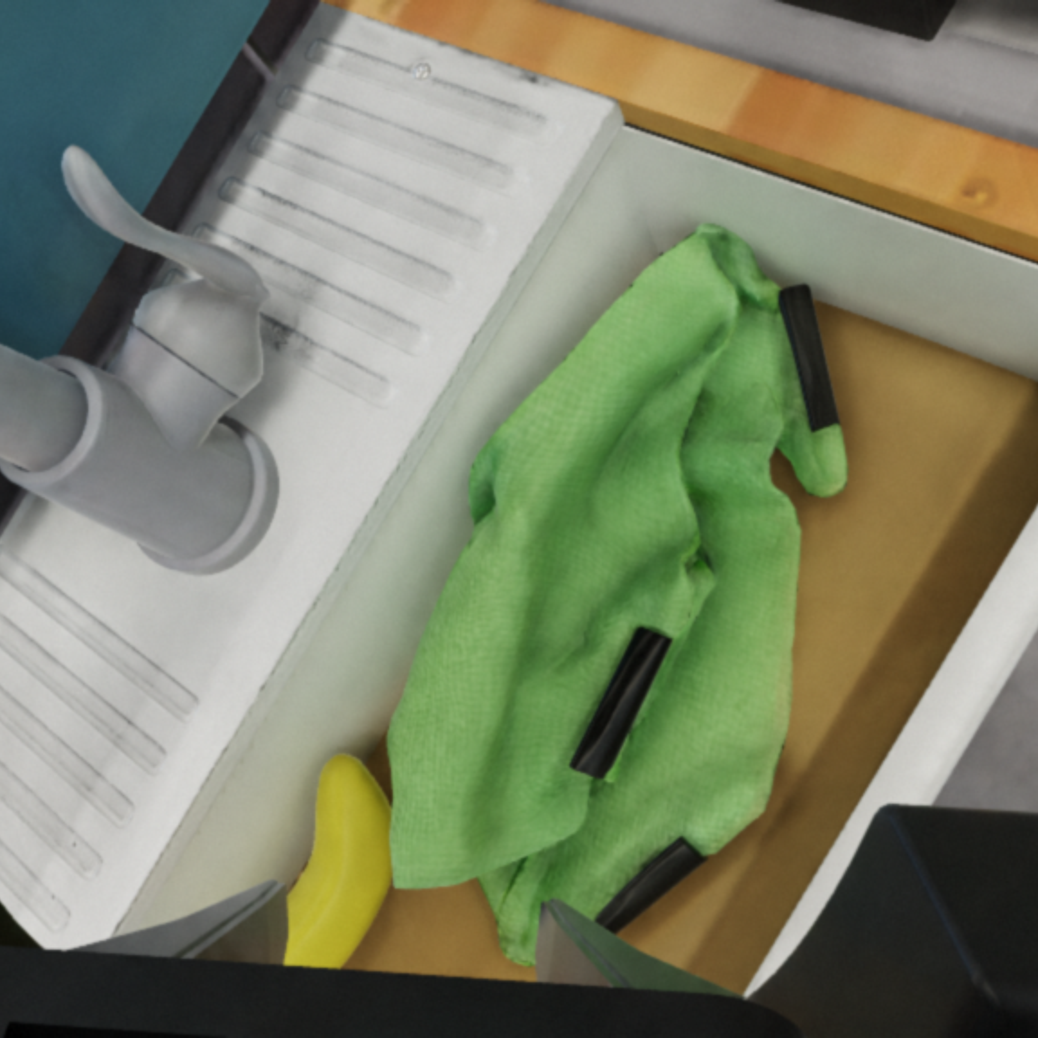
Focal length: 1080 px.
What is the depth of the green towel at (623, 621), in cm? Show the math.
True size: about 24.5 cm
Edges: (515, 962), (744, 241)
Apparent size = sqrt((744 - 515)^2 + (962 - 241)^2) = 756 px
Depth = focal length * true size / apparent size = 1080 * 24.5 / 756 = 35.0 cm
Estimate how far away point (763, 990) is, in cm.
6.4
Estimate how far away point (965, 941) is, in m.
0.042
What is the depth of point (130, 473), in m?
0.273
